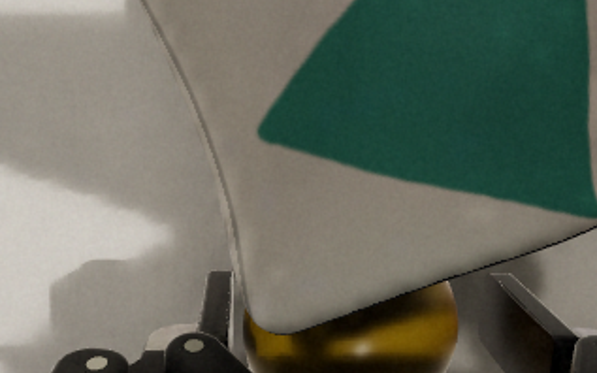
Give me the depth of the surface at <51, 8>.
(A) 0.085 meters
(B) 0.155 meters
(B) 0.155 meters

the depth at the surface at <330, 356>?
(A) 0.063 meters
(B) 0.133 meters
(B) 0.133 meters

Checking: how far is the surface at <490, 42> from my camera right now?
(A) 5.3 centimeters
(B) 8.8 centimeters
(B) 8.8 centimeters

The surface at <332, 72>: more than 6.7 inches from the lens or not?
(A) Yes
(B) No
(B) No

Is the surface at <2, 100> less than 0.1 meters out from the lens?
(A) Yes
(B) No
(B) No

